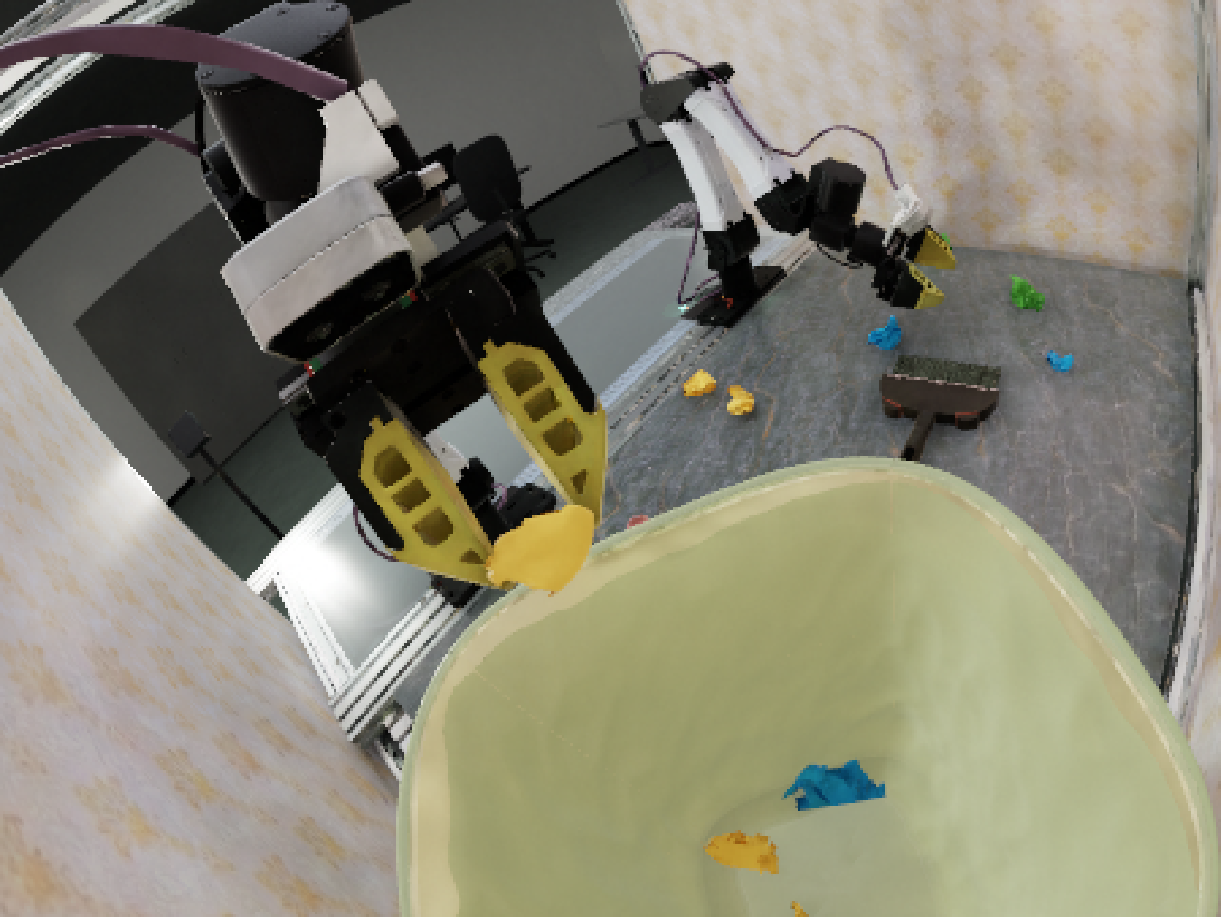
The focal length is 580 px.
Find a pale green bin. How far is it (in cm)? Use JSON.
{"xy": [435, 842], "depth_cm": 17.4}
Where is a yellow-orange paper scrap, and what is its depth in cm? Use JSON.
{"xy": [552, 568], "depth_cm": 16.2}
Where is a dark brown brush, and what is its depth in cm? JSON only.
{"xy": [967, 400], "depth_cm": 61.3}
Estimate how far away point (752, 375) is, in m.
0.819
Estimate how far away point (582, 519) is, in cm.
16.4
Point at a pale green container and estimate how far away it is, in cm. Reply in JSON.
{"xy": [913, 861], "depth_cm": 32.6}
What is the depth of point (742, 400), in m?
0.745
